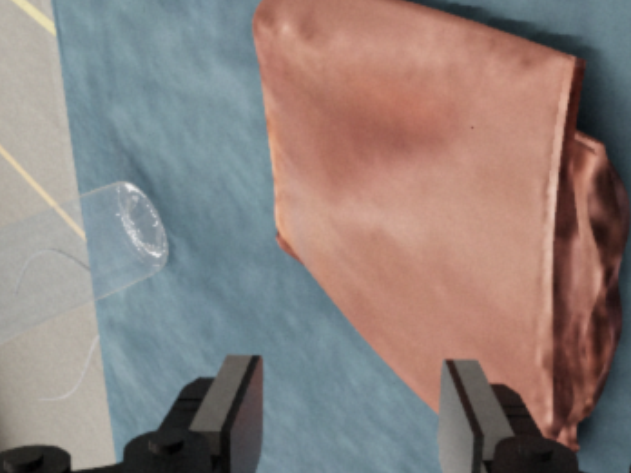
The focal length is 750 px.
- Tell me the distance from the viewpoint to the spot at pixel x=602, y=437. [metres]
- Approx. 0.235 m
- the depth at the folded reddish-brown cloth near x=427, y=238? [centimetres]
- Approx. 21.4 cm
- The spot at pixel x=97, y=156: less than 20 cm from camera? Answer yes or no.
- No
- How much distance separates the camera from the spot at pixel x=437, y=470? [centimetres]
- Approx. 31.2 cm
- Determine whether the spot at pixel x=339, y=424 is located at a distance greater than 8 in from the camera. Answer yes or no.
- Yes
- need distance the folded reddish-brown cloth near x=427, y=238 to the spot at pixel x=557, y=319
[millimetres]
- Approx. 43 mm
